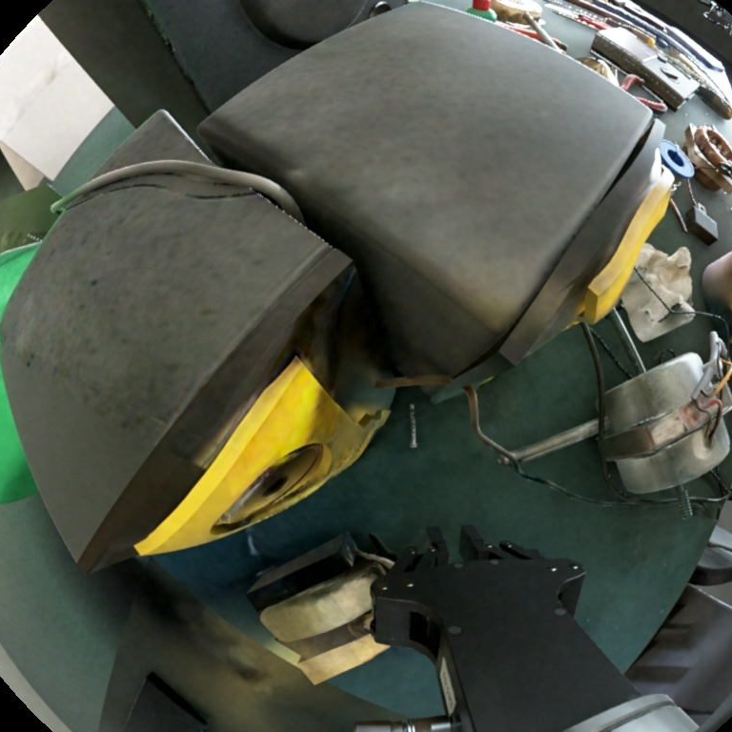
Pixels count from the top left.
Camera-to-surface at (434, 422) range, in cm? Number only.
21.9
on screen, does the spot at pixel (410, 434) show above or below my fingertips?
Above
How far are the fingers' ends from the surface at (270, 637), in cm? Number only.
17.3
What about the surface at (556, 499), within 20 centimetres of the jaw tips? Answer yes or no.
Yes
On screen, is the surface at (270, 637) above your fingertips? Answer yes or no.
No
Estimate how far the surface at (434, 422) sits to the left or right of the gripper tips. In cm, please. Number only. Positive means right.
-0.3
